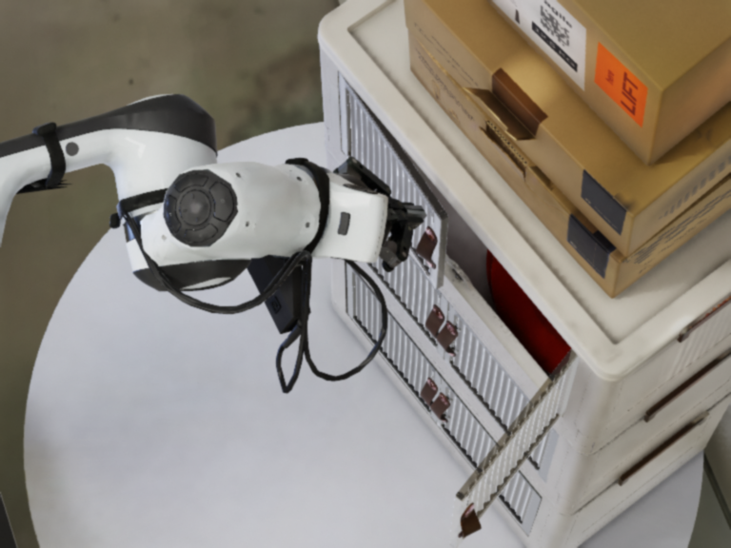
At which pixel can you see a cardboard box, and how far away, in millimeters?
[713,203], 1998 millimeters

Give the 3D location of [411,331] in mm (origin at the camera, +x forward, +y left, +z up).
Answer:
(2598, -57, -71)

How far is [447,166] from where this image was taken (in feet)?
6.833

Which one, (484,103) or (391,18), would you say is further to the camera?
(391,18)

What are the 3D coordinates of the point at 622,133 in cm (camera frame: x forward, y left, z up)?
(185.0, -22.6, 12.3)

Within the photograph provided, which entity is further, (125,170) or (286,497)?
(286,497)

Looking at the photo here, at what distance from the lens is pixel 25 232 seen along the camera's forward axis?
3719 millimetres

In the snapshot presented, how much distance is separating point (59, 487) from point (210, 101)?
46.04 inches

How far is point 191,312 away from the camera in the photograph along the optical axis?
114.22 inches

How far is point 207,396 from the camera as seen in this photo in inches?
112.53

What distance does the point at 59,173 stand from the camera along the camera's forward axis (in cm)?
191.9

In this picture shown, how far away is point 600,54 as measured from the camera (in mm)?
1765

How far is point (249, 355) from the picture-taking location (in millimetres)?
2879

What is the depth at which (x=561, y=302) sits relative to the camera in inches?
80.02

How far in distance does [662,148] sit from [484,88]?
7.50 inches

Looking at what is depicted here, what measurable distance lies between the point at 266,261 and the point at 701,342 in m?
0.469

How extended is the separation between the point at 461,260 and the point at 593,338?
355 mm

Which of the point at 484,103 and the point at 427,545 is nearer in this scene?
the point at 484,103
